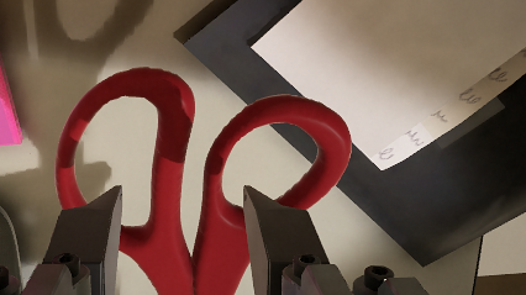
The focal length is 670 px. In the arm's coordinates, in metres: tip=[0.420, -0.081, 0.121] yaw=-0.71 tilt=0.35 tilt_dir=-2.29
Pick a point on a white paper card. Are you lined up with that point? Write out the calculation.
White paper card: at (390, 0)
Spot straight below the gripper: (185, 45)
Gap right in the picture ≈ 0.077 m
Gap up in the picture ≈ 0.024 m
Picture right, in the arm's axes = (cos(yaw), sin(yaw)) = (cos(-0.71), sin(-0.71)) = (0.758, -0.652)
Picture up, in the arm's axes = (-sin(yaw), cos(yaw)) = (0.652, 0.758)
Move = gap right * picture right + gap up * picture up = 0.077 * (0.758, -0.652) + 0.024 * (0.652, 0.758) = (0.074, -0.032) m
Goal = tip + move = (0.420, -0.081) + (0.074, -0.032) = (0.494, -0.113) m
Distance to move = sqrt(0.074^2 + (-0.032)^2) = 0.081 m
Lined up (within 0.02 m)? 0.081 >= 0.02, so no
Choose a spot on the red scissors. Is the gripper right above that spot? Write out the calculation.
Red scissors: at (163, 257)
Spot straight below the gripper: (185, 45)
Gap right in the picture ≈ -0.006 m
Gap up in the picture ≈ -0.036 m
Picture right, in the arm's axes = (cos(yaw), sin(yaw)) = (cos(-0.71), sin(-0.71)) = (0.758, -0.652)
Picture up, in the arm's axes = (-sin(yaw), cos(yaw)) = (0.652, 0.758)
Move = gap right * picture right + gap up * picture up = -0.006 * (0.758, -0.652) + (-0.036) * (0.652, 0.758) = (-0.028, -0.023) m
Goal = tip + move = (0.420, -0.081) + (-0.028, -0.023) = (0.392, -0.104) m
Distance to move = sqrt((-0.028)^2 + (-0.023)^2) = 0.036 m
Lined up (within 0.02 m)? 0.036 >= 0.02, so no
